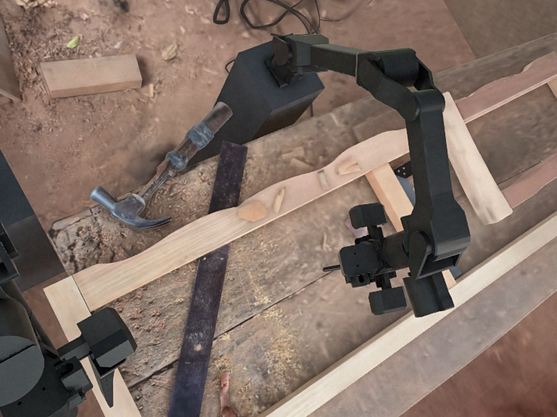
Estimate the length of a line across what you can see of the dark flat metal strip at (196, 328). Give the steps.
Real span ≈ 5.0 cm
Opposite edges: (185, 326), (214, 332)
Apparent span = √((214 - 185)² + (332 - 326)²) = 30 px
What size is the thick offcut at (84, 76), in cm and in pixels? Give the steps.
Real span ≈ 29.1 cm
Opposite edges: (45, 80), (139, 71)
Apparent span = √((139 - 45)² + (80 - 71)²) = 94 px
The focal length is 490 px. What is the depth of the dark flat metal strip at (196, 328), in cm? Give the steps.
Depth = focal length × real span / apparent span = 490 × 5.0 / 30 = 81.7 cm
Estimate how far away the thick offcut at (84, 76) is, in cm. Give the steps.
Depth = focal length × real span / apparent span = 490 × 29.1 / 94 = 151.7 cm
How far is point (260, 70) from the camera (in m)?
1.017
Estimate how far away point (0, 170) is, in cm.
80.9
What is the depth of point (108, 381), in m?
0.503
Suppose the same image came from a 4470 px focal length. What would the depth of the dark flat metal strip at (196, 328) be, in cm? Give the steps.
Depth = focal length × real span / apparent span = 4470 × 5.0 / 30 = 745.0 cm
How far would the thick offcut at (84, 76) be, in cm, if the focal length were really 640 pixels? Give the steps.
Depth = focal length × real span / apparent span = 640 × 29.1 / 94 = 198.1 cm
